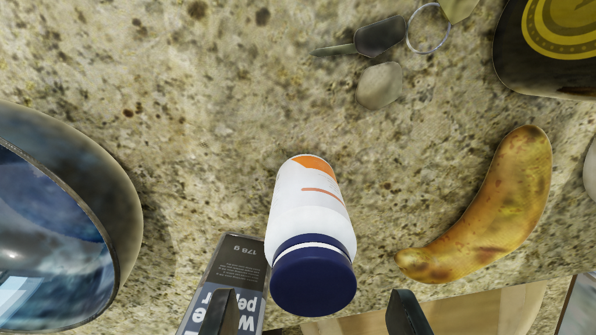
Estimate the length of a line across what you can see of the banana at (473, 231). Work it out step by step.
Actual size ≈ 14.0 cm
Edge pixels: (426, 283), (551, 149)
Apparent size = √((551 − 426)² + (283 − 149)²) = 183 px
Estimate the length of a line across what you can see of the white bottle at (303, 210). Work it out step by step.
Actual size ≈ 4.4 cm
Edge pixels: (269, 213), (346, 208)
Apparent size = √((346 − 269)² + (213 − 208)²) = 77 px
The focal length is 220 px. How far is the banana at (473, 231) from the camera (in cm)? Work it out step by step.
Distance from the camera = focal length × actual size / apparent size = 220 × 14.0 / 183 = 16.8 cm
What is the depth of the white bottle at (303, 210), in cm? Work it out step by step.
Distance from the camera = focal length × actual size / apparent size = 220 × 4.4 / 77 = 12.6 cm
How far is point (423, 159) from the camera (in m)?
0.185
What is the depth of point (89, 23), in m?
0.145
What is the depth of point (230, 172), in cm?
19.0
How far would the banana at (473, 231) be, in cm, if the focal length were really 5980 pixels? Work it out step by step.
Distance from the camera = focal length × actual size / apparent size = 5980 × 14.0 / 183 = 457.5 cm
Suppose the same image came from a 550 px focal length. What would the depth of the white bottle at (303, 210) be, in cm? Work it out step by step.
Distance from the camera = focal length × actual size / apparent size = 550 × 4.4 / 77 = 31.4 cm
